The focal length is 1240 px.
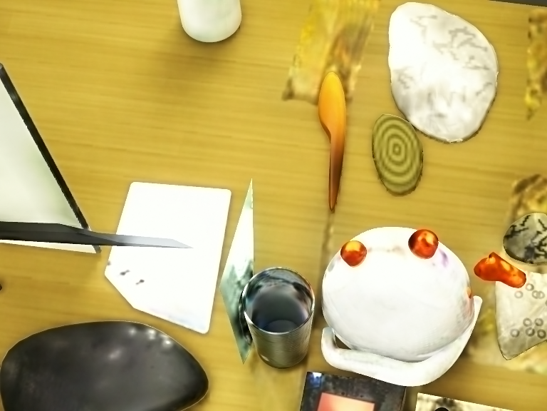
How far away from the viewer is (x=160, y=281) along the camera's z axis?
1.584 meters

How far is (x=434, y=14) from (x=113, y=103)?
1.556 ft

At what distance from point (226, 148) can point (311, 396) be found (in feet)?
1.296

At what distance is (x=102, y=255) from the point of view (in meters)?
1.613

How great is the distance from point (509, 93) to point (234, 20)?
40.0cm

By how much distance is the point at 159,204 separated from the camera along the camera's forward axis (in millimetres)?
1641

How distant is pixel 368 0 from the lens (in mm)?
1798

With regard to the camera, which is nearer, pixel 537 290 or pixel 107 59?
pixel 537 290

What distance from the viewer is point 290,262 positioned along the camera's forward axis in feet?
5.224

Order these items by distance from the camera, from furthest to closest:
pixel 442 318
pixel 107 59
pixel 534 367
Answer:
pixel 107 59 > pixel 534 367 > pixel 442 318

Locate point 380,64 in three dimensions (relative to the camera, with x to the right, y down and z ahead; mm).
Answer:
(151, -198, 1740)

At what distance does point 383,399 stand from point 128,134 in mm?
529

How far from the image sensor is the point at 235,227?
1623 millimetres

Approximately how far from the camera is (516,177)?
64.40 inches

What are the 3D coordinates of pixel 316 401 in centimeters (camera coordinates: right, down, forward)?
(5.1, 22.9, 145.0)

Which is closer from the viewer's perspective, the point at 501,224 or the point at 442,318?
the point at 442,318

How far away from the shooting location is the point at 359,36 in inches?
69.54
